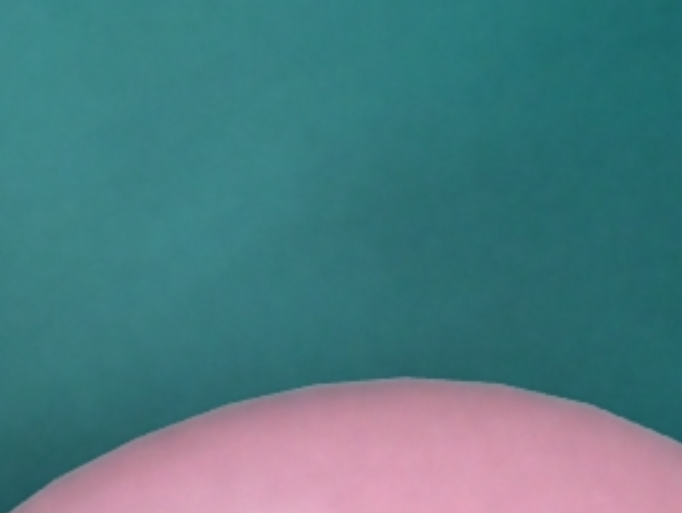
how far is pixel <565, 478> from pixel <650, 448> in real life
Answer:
0.5 cm
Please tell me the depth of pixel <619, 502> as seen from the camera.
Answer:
5.9 cm
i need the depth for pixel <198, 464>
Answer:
6.0 cm
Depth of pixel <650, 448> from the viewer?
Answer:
6.2 cm
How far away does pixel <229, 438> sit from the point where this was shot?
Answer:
6.0 cm
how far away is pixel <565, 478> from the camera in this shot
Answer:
5.9 cm
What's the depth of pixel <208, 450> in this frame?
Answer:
6.0 cm
